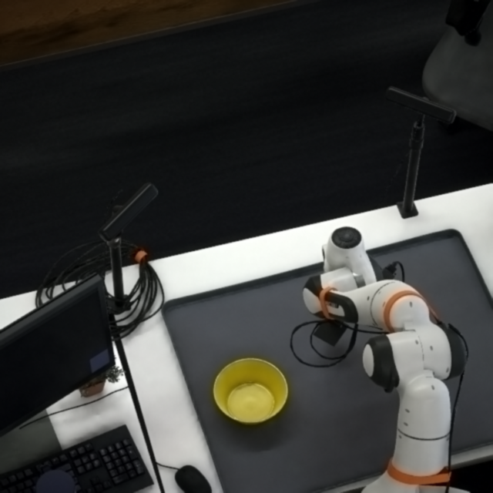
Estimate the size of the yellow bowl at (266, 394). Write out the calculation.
Physical size: about 17.5 cm
Edge pixels: (218, 406), (282, 374)
Size in the image = sqrt((282 - 218)^2 + (406 - 374)^2) = 72 px
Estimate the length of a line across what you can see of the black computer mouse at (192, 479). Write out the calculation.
Physical size: about 7.5 cm
Edge pixels: (175, 479), (206, 479)
Size in the image = 206 - 175 = 31 px
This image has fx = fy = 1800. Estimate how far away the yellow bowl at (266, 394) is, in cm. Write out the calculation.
Depth = focal length * physical size / size in the image = 1800 * 17.5 / 72 = 437.5 cm
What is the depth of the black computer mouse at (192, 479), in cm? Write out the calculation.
Depth = focal length * physical size / size in the image = 1800 * 7.5 / 31 = 435.5 cm
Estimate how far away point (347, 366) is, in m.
4.445
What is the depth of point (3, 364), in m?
3.988
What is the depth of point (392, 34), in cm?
603.8
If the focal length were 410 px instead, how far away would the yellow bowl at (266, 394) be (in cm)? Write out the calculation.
Depth = focal length * physical size / size in the image = 410 * 17.5 / 72 = 99.7 cm
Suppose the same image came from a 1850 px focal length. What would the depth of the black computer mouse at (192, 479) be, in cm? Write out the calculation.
Depth = focal length * physical size / size in the image = 1850 * 7.5 / 31 = 447.6 cm
